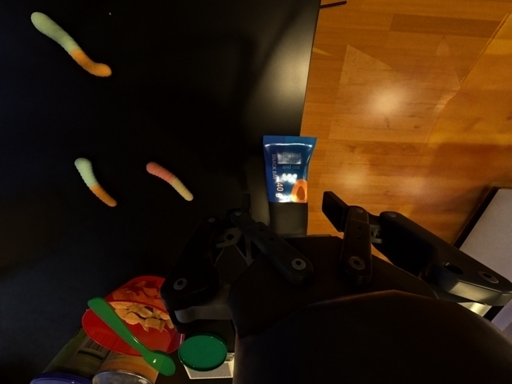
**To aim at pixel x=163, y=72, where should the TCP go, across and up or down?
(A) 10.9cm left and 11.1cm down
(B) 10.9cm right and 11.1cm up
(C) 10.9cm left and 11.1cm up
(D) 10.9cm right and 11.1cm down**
(C)

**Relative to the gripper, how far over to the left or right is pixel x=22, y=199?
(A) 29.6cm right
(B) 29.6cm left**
(B)

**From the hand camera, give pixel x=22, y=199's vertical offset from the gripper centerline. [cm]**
0.8cm down

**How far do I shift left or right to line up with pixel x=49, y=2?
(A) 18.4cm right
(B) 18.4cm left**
(B)

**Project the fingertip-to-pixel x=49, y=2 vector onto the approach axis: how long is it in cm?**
1.3cm

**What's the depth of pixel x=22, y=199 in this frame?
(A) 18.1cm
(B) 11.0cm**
(A)

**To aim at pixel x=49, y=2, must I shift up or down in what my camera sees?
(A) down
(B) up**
(B)

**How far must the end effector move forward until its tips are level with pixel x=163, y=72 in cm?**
1.4cm

